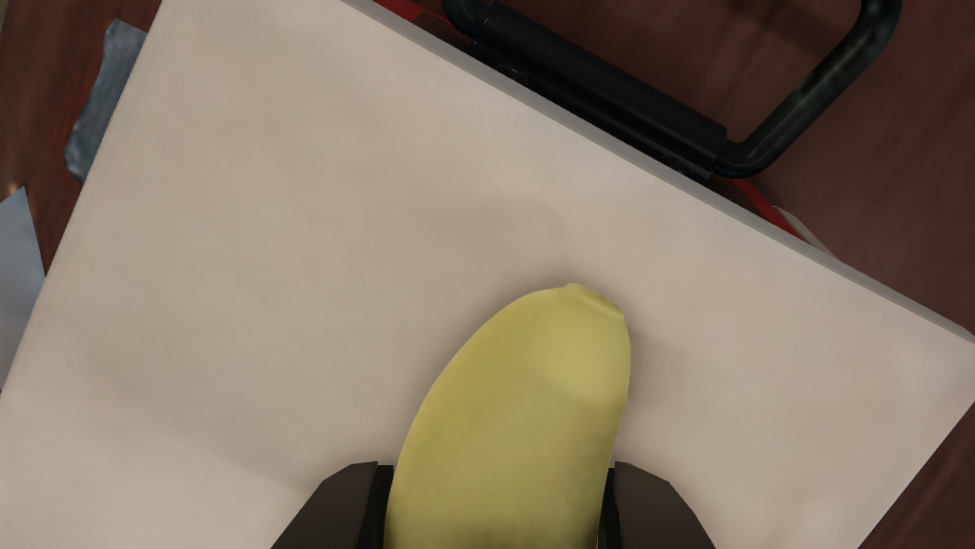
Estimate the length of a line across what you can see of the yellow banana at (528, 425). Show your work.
True size ≈ 2.8 cm
Edges: (421, 404), (614, 443)
Size in the image = √((614 - 421)² + (443 - 404)²) = 197 px
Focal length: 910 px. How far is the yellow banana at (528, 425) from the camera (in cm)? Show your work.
Distance from the camera = focal length · true size / size in the image = 910 · 2.8 / 197 = 12.9 cm
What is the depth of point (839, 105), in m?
0.243
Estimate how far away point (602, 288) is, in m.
0.152
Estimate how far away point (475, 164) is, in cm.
14.6
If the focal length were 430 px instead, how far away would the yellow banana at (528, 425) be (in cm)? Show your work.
Distance from the camera = focal length · true size / size in the image = 430 · 2.8 / 197 = 6.1 cm
